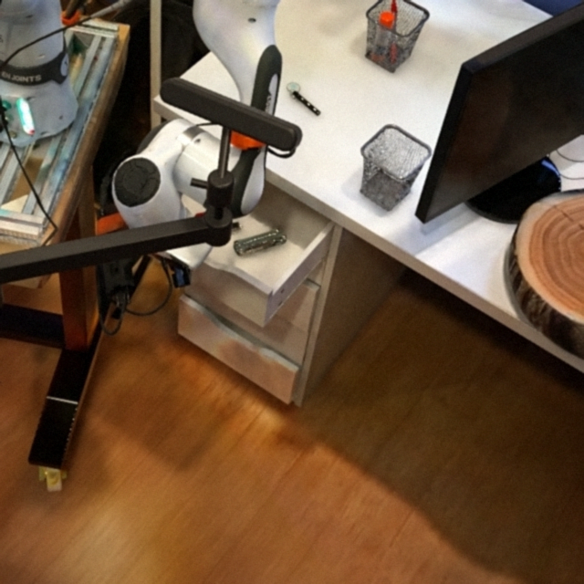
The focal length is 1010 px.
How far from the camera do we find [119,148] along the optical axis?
252.9 centimetres

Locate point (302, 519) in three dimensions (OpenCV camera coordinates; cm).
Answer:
(2.3, 49.7, 221.1)

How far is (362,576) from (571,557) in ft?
1.55

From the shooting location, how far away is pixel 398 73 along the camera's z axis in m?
1.99

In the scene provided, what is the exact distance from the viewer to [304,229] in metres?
1.92

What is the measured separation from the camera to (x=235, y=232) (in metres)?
1.90

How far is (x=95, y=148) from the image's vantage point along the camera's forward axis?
1813mm

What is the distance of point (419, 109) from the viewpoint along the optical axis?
1.94 metres

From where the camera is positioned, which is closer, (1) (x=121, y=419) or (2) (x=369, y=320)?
(1) (x=121, y=419)

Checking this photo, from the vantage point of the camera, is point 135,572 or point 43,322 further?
point 43,322

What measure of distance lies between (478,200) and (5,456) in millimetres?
1172

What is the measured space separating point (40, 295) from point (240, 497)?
0.71 m

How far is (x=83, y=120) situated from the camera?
1721 millimetres

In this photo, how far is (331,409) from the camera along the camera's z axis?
7.803 ft

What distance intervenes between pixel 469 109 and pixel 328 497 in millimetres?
1094

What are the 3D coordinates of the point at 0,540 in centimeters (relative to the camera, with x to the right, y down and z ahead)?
(-60.7, 51.8, 211.0)

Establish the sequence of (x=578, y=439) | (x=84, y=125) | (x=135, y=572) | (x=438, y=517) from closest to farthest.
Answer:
(x=84, y=125) < (x=135, y=572) < (x=438, y=517) < (x=578, y=439)
